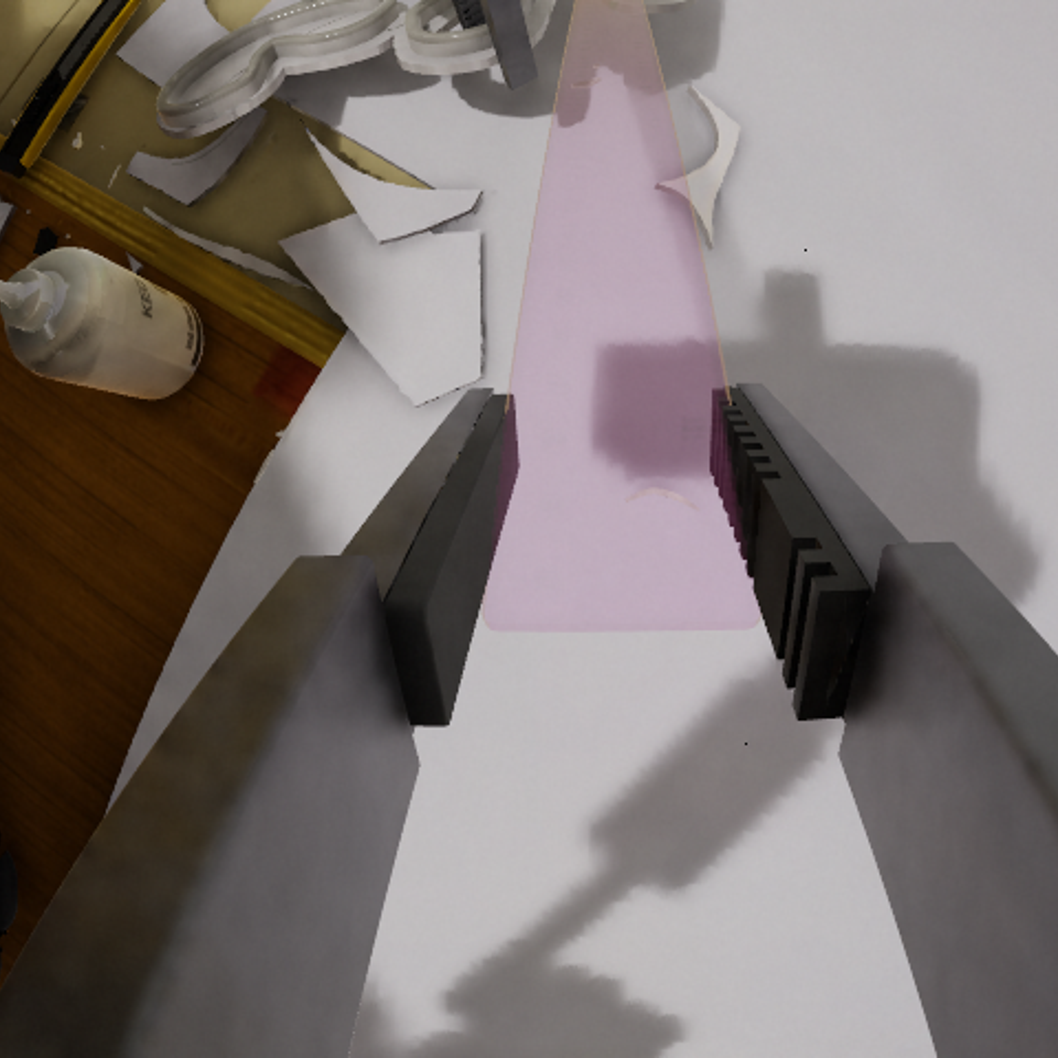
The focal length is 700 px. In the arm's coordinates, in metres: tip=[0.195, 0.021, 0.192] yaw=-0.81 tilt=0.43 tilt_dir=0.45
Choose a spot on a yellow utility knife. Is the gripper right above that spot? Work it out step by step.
Yellow utility knife: pixel (47, 113)
Spot straight below the gripper: (542, 471)
Gap right in the picture ≈ -0.288 m
Gap up in the picture ≈ 0.219 m
Picture right, in the arm's axes = (cos(yaw), sin(yaw)) = (cos(-0.81), sin(-0.81)) = (0.689, -0.724)
Picture up, in the arm's axes = (-sin(yaw), cos(yaw)) = (0.724, 0.689)
Move = gap right × picture right + gap up × picture up = -0.288 × (0.689, -0.724) + 0.219 × (0.724, 0.689) = (-0.040, 0.359) m
Target = tip + move = (0.195, 0.021) + (-0.040, 0.359) = (0.155, 0.380) m
Distance to move = √((-0.040)² + 0.359²) = 0.361 m
Lined up (within 0.02 m)? 0.361 ≥ 0.02, so no
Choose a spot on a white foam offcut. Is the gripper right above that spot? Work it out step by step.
White foam offcut: pixel (402, 314)
Spot straight below the gripper: (542, 471)
Gap right in the picture ≈ -0.063 m
Gap up in the picture ≈ 0.074 m
Picture right, in the arm's axes = (cos(yaw), sin(yaw)) = (cos(-0.81), sin(-0.81)) = (0.689, -0.724)
Picture up, in the arm's axes = (-sin(yaw), cos(yaw)) = (0.724, 0.689)
Move = gap right × picture right + gap up × picture up = -0.063 × (0.689, -0.724) + 0.074 × (0.724, 0.689) = (0.010, 0.097) m
Target = tip + move = (0.195, 0.021) + (0.010, 0.097) = (0.205, 0.118) m
Distance to move = √(0.010² + 0.097²) = 0.098 m
Lined up (within 0.02 m)? 0.098 ≥ 0.02, so no
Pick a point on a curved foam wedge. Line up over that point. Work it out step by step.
Curved foam wedge: pixel (389, 208)
Spot straight below the gripper: (542, 471)
Gap right in the picture ≈ -0.071 m
Gap up in the picture ≈ 0.124 m
Picture right, in the arm's axes = (cos(yaw), sin(yaw)) = (cos(-0.81), sin(-0.81)) = (0.689, -0.724)
Picture up, in the arm's axes = (-sin(yaw), cos(yaw)) = (0.724, 0.689)
Move = gap right × picture right + gap up × picture up = -0.071 × (0.689, -0.724) + 0.124 × (0.724, 0.689) = (0.041, 0.137) m
Target = tip + move = (0.195, 0.021) + (0.041, 0.137) = (0.236, 0.158) m
Distance to move = √(0.041² + 0.137²) = 0.143 m
Lined up before the move (within 0.02 m)? 0.143 ≥ 0.02, so no
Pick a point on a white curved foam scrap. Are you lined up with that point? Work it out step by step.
White curved foam scrap: pixel (188, 179)
Spot straight below the gripper: (542, 471)
Gap right in the picture ≈ -0.184 m
Gap up in the picture ≈ 0.159 m
Picture right, in the arm's axes = (cos(yaw), sin(yaw)) = (cos(-0.81), sin(-0.81)) = (0.689, -0.724)
Picture up, in the arm's axes = (-sin(yaw), cos(yaw)) = (0.724, 0.689)
Move = gap right × picture right + gap up × picture up = -0.184 × (0.689, -0.724) + 0.159 × (0.724, 0.689) = (-0.012, 0.243) m
Target = tip + move = (0.195, 0.021) + (-0.012, 0.243) = (0.183, 0.264) m
Distance to move = √((-0.012)² + 0.243²) = 0.243 m
Lined up (within 0.02 m)? 0.243 ≥ 0.02, so no
